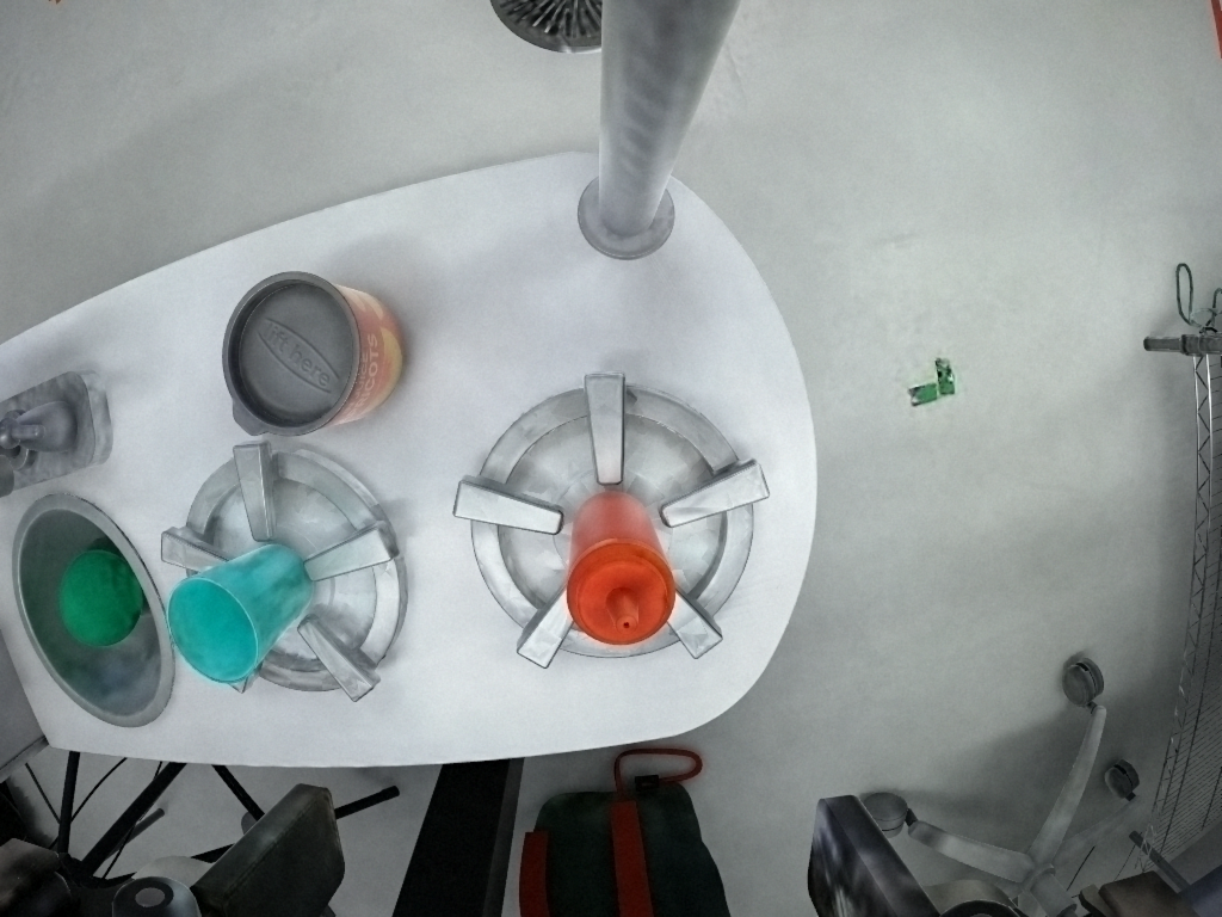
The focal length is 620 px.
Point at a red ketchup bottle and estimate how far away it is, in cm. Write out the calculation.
Location: (613, 514)
Opposite edges: (571, 538), (652, 524)
Span in the image = sqrt((652 - 571)^2 + (538 - 524)^2) = 82 px
Actual span: about 3.2 cm
Depth = focal length * actual span / span in the image = 620 * 3.2 / 82 = 24.2 cm
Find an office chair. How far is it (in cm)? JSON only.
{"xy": [1020, 872], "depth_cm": 71.2}
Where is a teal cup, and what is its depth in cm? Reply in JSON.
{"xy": [259, 596], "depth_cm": 22.5}
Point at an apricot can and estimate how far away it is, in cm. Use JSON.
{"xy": [365, 307], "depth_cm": 23.9}
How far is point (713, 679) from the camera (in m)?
0.304
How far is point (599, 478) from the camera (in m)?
0.262
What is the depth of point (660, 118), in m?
0.128
